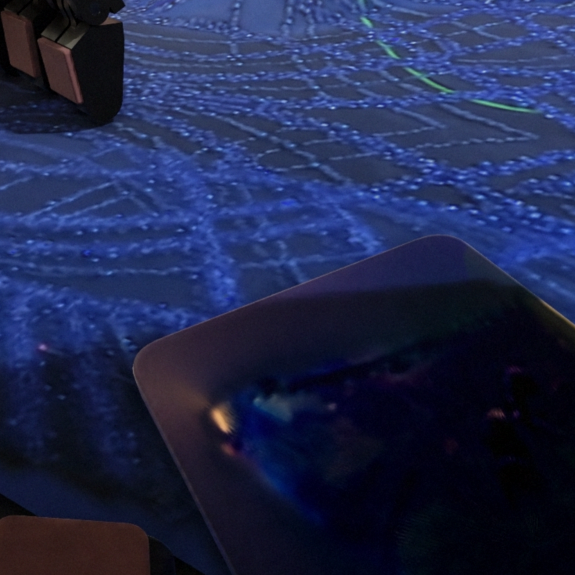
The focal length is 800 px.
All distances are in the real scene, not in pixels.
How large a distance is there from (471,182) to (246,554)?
0.459 feet

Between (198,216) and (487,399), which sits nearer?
(487,399)

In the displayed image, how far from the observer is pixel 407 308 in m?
0.17

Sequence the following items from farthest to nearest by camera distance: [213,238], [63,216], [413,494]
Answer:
[63,216], [213,238], [413,494]

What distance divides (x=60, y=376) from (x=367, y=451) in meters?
0.08

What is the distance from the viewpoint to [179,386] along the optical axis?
0.16 m

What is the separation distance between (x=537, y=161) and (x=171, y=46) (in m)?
0.19

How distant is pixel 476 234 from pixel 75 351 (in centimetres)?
10.5

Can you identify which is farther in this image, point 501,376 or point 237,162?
point 237,162

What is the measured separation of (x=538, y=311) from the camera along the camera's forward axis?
16.7 centimetres

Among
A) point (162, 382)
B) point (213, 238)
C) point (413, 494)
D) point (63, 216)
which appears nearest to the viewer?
point (413, 494)

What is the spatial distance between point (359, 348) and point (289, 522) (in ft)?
0.15

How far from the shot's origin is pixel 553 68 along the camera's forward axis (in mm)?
288

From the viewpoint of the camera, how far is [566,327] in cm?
16.2

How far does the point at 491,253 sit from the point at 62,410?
0.11 meters

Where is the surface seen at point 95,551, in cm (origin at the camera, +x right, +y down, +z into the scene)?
(-2.5, 3.5, 10.4)

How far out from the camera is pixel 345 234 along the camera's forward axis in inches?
8.54

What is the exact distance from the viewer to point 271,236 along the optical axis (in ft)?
0.72

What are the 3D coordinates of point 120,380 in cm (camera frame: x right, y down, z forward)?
(-3.7, 2.1, 18.0)

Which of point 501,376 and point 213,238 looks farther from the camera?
point 213,238

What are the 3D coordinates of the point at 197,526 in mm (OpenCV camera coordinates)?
(-16, 43, 144)

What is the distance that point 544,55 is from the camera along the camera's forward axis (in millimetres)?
298

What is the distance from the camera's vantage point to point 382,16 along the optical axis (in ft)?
1.16
